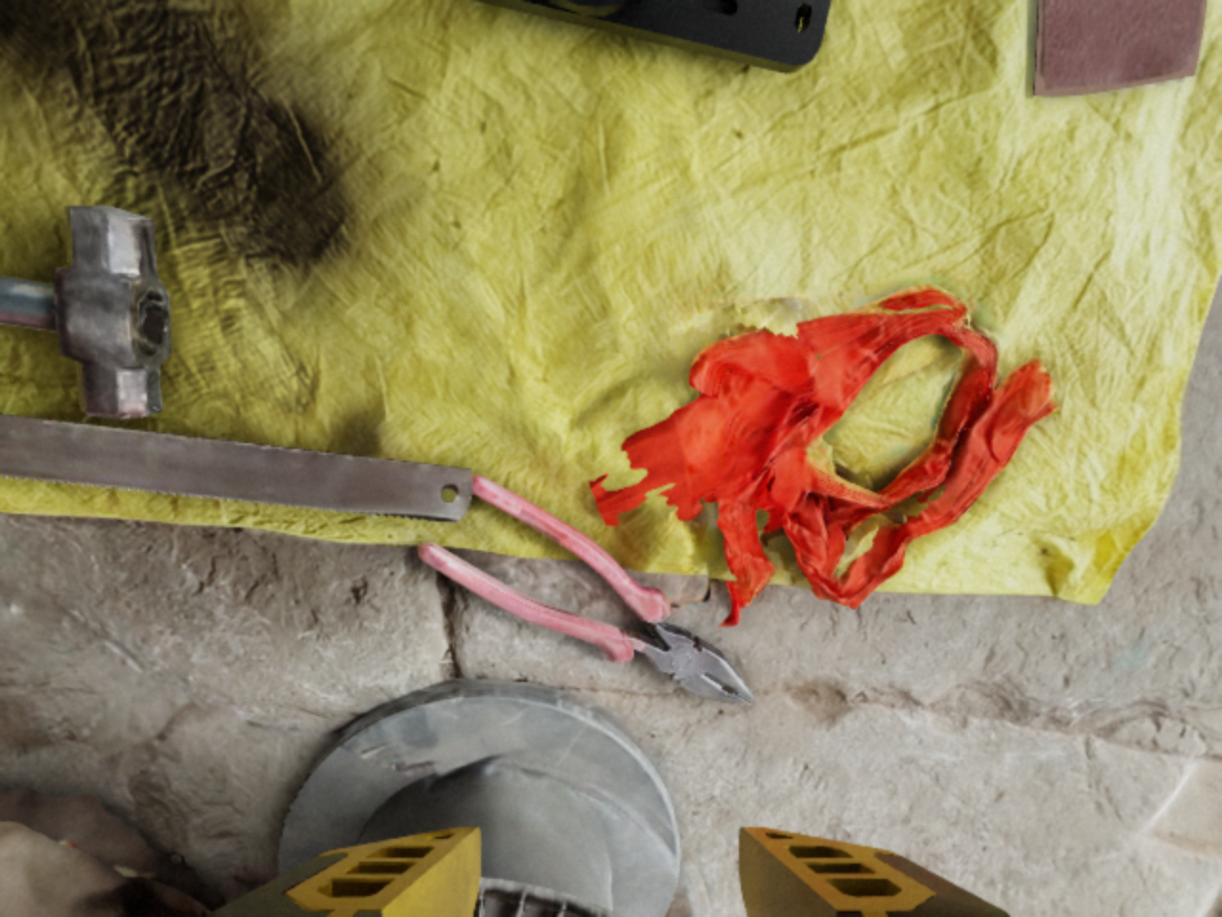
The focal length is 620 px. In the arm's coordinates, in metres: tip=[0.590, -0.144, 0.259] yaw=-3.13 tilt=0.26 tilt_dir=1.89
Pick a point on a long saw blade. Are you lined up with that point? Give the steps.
Long saw blade: pixel (409, 491)
Where the gripper would land: (582, 543)
Error right in the image ≈ -0.087 m
Error up in the image ≈ 0.032 m
Image right, in the arm's axes = (cos(yaw), sin(yaw)) = (cos(-3.13), sin(-3.13)) = (-1.000, -0.012)
Image up, in the arm's axes = (-sin(yaw), cos(yaw)) = (0.012, -1.000)
Move = error right × image right + error up × image up = -0.087 × (-1.000, -0.012) + 0.032 × (0.012, -1.000) = (0.087, -0.031) m
New position = tip + move = (0.590, -0.144) + (0.087, -0.031) = (0.677, -0.175) m
Distance to move = √(0.087² + (-0.031)²) = 0.092 m
Lined up (within 0.02 m)? 0.092 ≥ 0.02, so no
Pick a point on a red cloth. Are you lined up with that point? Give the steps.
Red cloth: pixel (726, 461)
Where the gripper would land: (582, 543)
Error right in the image ≈ 0.074 m
Error up in the image ≈ 0.047 m
Image right, in the arm's axes = (cos(yaw), sin(yaw)) = (cos(-3.13), sin(-3.13)) = (-1.000, -0.012)
Image up, in the arm's axes = (-sin(yaw), cos(yaw)) = (0.012, -1.000)
Move = error right × image right + error up × image up = 0.074 × (-1.000, -0.012) + 0.047 × (0.012, -1.000) = (-0.073, -0.048) m
New position = tip + move = (0.590, -0.144) + (-0.073, -0.048) = (0.517, -0.192) m
Distance to move = √((-0.073)² + (-0.048)²) = 0.087 m
Lined up (within 0.02 m)? 0.087 ≥ 0.02, so no
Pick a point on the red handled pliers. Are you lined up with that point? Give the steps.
Red handled pliers: pixel (680, 652)
Where the gripper would land: (582, 543)
Error right in the image ≈ 0.056 m
Error up in the image ≈ -0.071 m
Image right, in the arm's axes = (cos(yaw), sin(yaw)) = (cos(-3.13), sin(-3.13)) = (-1.000, -0.012)
Image up, in the arm's axes = (-sin(yaw), cos(yaw)) = (0.012, -1.000)
Move = error right × image right + error up × image up = 0.056 × (-1.000, -0.012) + (-0.071) × (0.012, -1.000) = (-0.057, 0.070) m
New position = tip + move = (0.590, -0.144) + (-0.057, 0.070) = (0.533, -0.074) m
Distance to move = √((-0.057)² + 0.070²) = 0.090 m
Lined up (within 0.02 m)? 0.090 ≥ 0.02, so no
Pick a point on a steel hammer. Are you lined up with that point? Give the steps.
Steel hammer: pixel (113, 300)
Where the gripper would land: (582, 543)
Error right in the image ≈ -0.193 m
Error up in the image ≈ 0.126 m
Image right, in the arm's axes = (cos(yaw), sin(yaw)) = (cos(-3.13), sin(-3.13)) = (-1.000, -0.012)
Image up, in the arm's axes = (-sin(yaw), cos(yaw)) = (0.012, -1.000)
Move = error right × image right + error up × image up = -0.193 × (-1.000, -0.012) + 0.126 × (0.012, -1.000) = (0.195, -0.124) m
New position = tip + move = (0.590, -0.144) + (0.195, -0.124) = (0.785, -0.268) m
Distance to move = √(0.195² + (-0.124)²) = 0.231 m
Lined up (within 0.02 m)? 0.231 ≥ 0.02, so no
